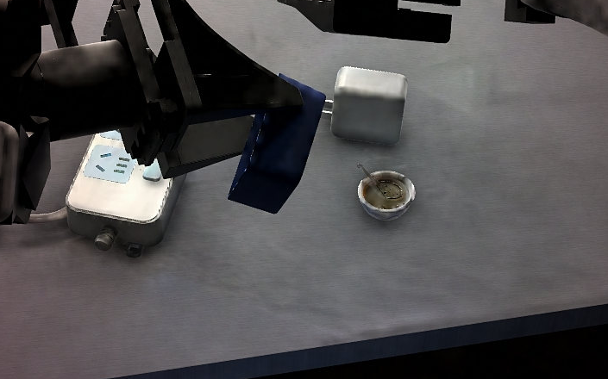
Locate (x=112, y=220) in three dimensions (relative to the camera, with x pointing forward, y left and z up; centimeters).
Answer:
(107.5, 13.7, -2.3)

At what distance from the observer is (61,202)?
3.682ft

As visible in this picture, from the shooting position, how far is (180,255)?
1093 millimetres

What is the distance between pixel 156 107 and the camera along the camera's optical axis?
92.4 cm

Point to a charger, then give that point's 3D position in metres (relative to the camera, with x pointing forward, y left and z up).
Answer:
[378, 109], at (1.153, -0.057, 0.061)

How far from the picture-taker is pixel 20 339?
3.390 feet

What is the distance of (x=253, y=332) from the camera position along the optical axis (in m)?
1.048

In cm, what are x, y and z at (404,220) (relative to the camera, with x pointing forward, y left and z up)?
(112.8, -7.6, -2.4)

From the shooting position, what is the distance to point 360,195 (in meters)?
1.115

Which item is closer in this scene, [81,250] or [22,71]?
[22,71]

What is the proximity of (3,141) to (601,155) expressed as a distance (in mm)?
544

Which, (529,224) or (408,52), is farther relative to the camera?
(408,52)

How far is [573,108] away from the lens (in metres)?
1.222

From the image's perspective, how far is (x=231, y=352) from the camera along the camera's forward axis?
1035 millimetres

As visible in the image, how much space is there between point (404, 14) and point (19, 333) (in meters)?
0.346

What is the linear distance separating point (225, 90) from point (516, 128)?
34.1cm

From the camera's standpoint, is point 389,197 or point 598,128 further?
point 598,128

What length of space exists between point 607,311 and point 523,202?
0.363 ft
